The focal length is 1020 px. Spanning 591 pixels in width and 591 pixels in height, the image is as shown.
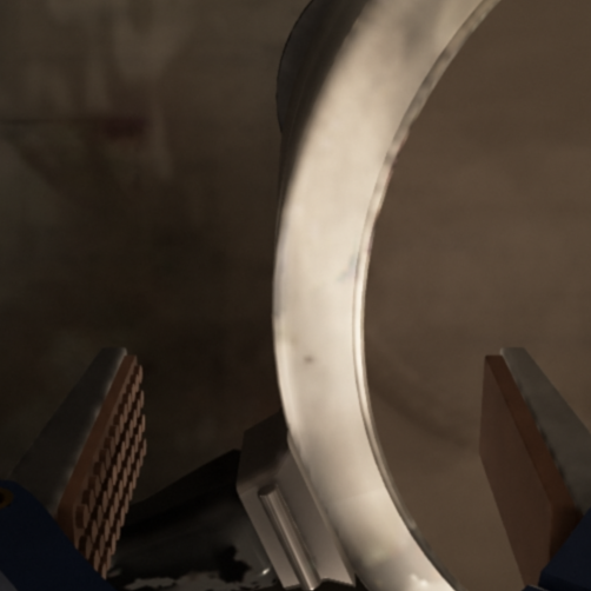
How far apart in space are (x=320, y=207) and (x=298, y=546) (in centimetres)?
7.5

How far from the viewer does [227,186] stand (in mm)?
413

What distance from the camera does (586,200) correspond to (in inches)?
16.03

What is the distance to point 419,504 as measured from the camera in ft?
1.101

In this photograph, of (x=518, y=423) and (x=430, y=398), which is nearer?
(x=518, y=423)

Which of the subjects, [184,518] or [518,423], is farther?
[184,518]

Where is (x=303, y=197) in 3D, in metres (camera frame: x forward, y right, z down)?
(0.215, 0.002, -0.021)

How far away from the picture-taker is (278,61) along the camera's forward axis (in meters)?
0.400

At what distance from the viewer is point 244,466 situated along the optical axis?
23.6 centimetres

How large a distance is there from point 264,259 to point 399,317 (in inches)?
2.40

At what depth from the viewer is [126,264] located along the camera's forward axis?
1.382 ft

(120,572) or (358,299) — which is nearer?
(358,299)

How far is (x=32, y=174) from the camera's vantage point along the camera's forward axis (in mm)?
411

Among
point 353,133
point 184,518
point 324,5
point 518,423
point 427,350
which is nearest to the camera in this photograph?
point 518,423

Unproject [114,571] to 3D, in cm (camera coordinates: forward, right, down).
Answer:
(23.8, -4.2, 6.5)

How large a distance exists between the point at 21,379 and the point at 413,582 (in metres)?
0.246

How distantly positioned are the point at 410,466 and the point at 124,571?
15.1 centimetres

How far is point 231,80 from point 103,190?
0.224 feet

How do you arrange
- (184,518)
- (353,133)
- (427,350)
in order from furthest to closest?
(427,350) > (184,518) > (353,133)

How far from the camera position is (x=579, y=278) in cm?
41.6

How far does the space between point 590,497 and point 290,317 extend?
0.101 m

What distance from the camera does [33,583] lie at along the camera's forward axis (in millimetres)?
107

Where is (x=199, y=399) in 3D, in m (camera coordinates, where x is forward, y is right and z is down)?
(0.436, -0.041, 0.045)
